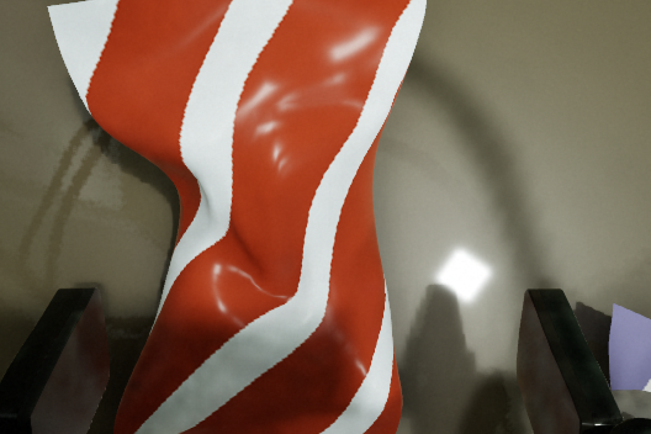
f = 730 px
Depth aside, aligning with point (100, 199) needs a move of 0.056 m to the left and 0.004 m up.
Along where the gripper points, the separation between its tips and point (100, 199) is 0.040 m.
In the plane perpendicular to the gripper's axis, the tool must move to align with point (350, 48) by 0.008 m to the right and 0.051 m up.
